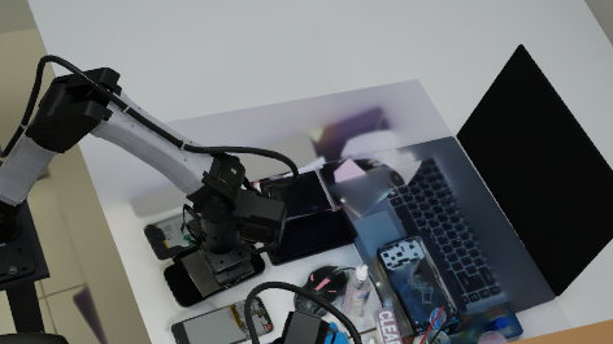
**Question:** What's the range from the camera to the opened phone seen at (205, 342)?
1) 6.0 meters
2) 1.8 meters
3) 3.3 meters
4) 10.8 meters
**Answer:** 2)

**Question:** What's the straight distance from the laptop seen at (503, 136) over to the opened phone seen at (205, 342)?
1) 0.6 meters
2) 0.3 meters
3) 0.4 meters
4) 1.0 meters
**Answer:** 1)

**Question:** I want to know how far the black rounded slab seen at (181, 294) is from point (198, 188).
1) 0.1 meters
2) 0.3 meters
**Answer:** 2)

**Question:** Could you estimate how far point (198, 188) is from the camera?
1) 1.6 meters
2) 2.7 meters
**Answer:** 1)

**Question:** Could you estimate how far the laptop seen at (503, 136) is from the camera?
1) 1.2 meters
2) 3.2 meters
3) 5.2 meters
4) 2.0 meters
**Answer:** 4)

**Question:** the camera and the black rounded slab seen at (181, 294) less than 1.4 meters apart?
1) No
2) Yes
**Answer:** 1)

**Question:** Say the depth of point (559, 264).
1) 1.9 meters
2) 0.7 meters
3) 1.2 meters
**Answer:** 1)

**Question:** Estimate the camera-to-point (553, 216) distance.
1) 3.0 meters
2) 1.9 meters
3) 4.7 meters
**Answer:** 2)

